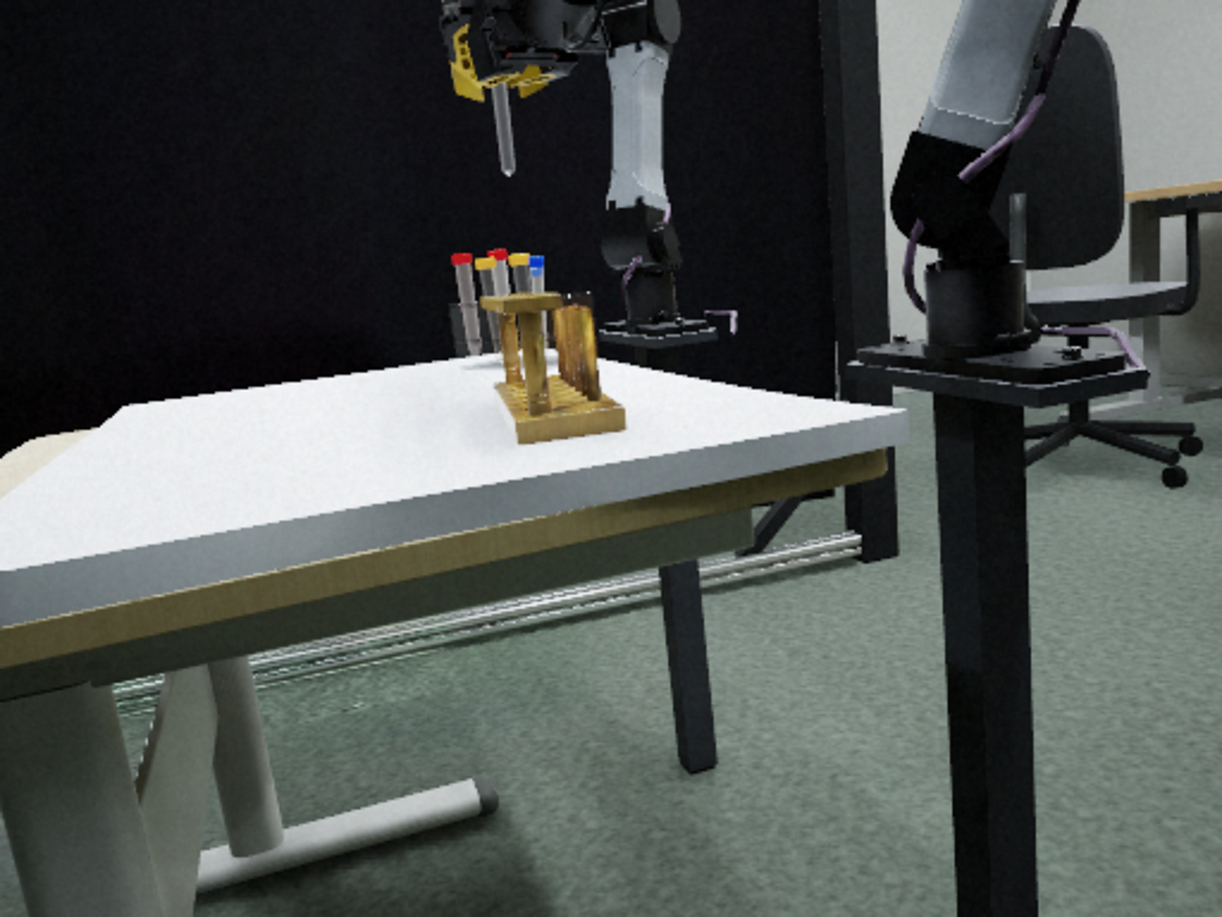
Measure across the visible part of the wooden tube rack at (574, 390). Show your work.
True span ≈ 8.6 cm
Edge pixels: (543, 293), (564, 439)
Span in pixels = sqrt((564 - 543)^2 + (439 - 293)^2) = 148 px
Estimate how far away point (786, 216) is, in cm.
215.8
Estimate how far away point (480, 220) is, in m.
1.98
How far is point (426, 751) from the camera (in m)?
1.52
